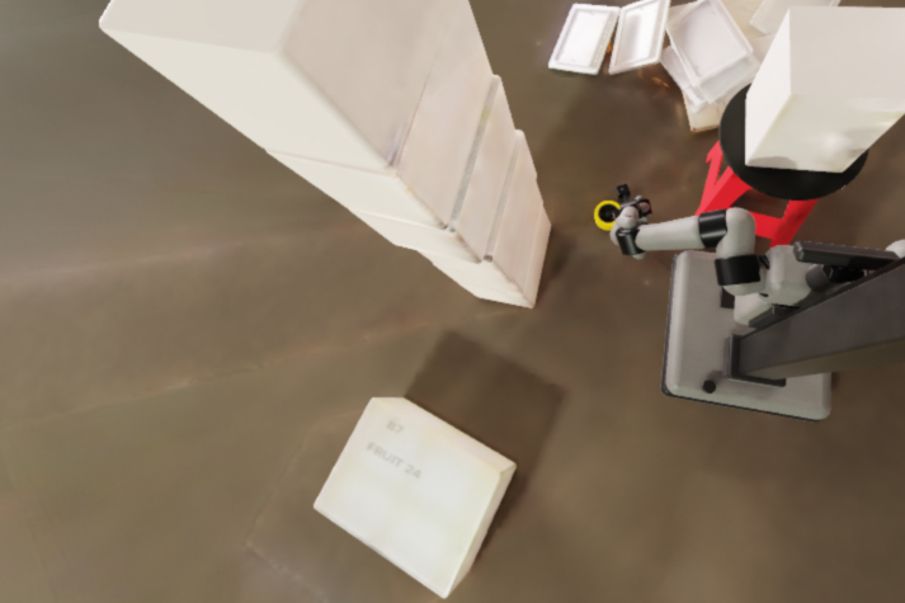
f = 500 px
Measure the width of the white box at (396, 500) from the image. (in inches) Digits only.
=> 20.6
